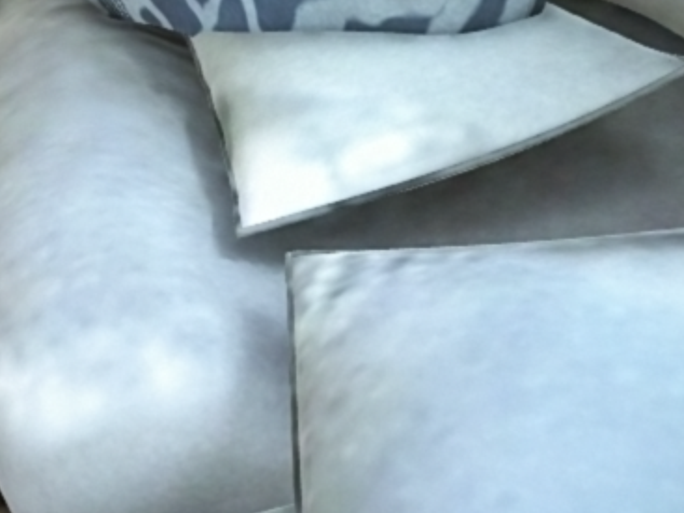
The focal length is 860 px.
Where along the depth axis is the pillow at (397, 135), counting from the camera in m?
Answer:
0.608 metres
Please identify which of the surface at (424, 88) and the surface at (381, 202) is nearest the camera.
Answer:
the surface at (424, 88)
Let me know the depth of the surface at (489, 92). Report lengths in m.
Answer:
0.623 metres
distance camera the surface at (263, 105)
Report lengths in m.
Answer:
0.667 metres
